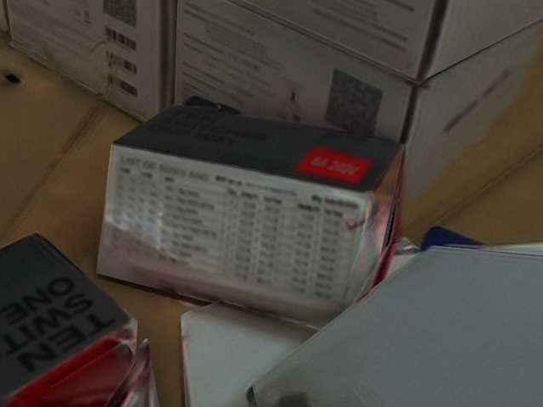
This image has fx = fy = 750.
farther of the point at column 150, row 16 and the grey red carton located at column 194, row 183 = point at column 150, row 16
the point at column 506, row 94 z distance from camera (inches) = 12.9
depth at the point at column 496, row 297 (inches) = 8.7
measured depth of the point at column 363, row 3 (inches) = 10.4
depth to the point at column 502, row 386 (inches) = 6.9
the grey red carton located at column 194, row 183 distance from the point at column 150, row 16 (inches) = 4.5
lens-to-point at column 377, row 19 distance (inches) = 10.3
